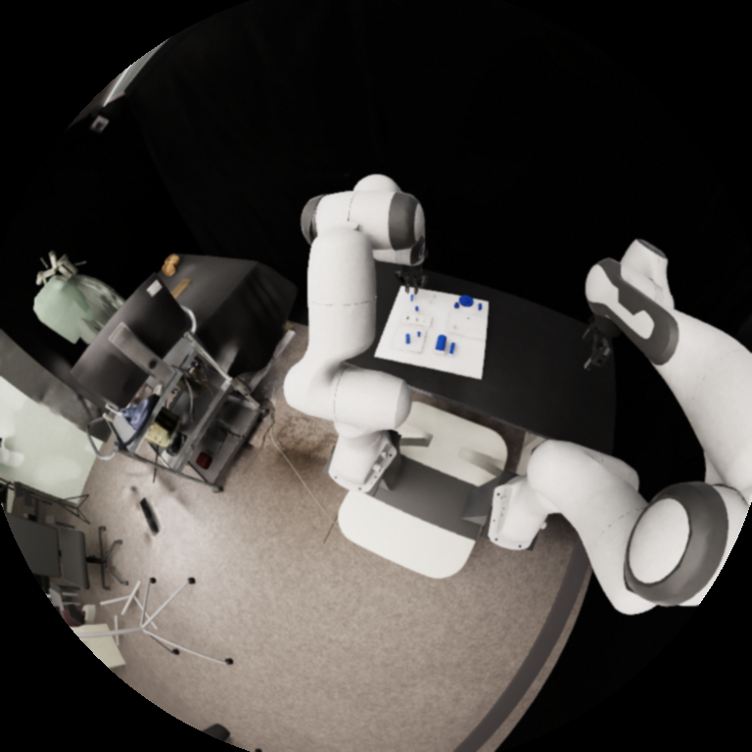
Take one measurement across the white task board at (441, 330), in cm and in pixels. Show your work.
True size ≈ 38.3 cm
Endpoints: (387, 319), (485, 340)
Size in the image = √((485 − 387)² + (340 − 319)²) = 100 px
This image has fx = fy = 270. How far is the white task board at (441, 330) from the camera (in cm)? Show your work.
Depth = focal length × true size ÷ size in the image = 270 × 38.3 ÷ 100 = 103.4 cm
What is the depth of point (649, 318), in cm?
19.6
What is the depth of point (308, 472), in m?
1.58
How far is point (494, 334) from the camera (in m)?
0.97
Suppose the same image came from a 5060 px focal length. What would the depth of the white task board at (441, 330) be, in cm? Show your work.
Depth = focal length × true size ÷ size in the image = 5060 × 38.3 ÷ 100 = 1938.0 cm
